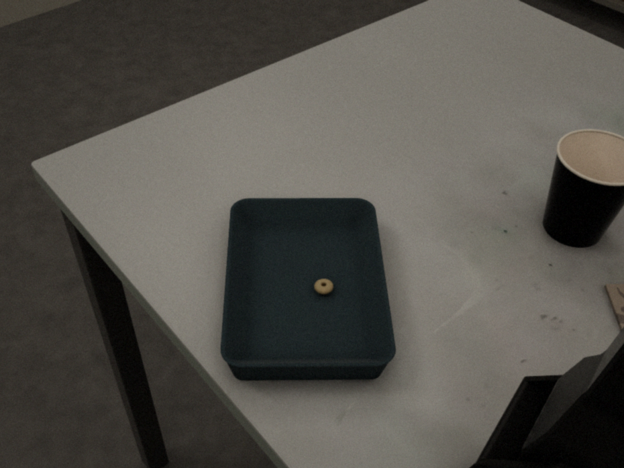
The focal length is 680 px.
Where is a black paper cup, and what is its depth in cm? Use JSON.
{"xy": [593, 190], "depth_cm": 64.9}
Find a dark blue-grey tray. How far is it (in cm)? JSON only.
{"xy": [323, 242], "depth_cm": 70.0}
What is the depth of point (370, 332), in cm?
61.1
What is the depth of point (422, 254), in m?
0.705
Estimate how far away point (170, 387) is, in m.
1.439
